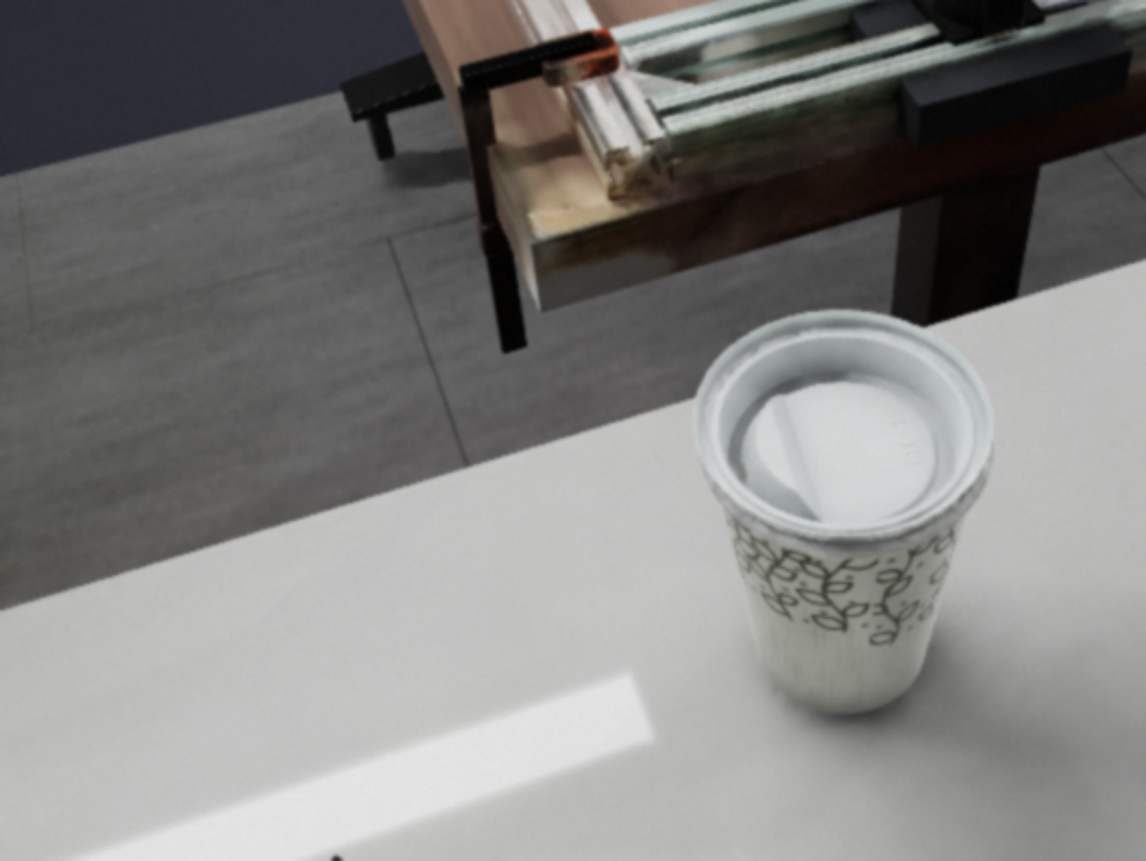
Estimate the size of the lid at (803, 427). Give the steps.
Real span ≈ 9.2 cm
Endpoints: (692, 427), (992, 427)
Span in the image = 992 − 692 = 300 px
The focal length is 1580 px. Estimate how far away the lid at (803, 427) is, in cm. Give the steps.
Distance = focal length × real span / span in the image = 1580 × 9.2 / 300 = 48.5 cm
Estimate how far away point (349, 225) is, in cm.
203.8
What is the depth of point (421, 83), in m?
1.986
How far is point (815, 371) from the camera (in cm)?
52.0
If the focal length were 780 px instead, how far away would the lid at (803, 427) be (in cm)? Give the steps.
Distance = focal length × real span / span in the image = 780 × 9.2 / 300 = 23.9 cm
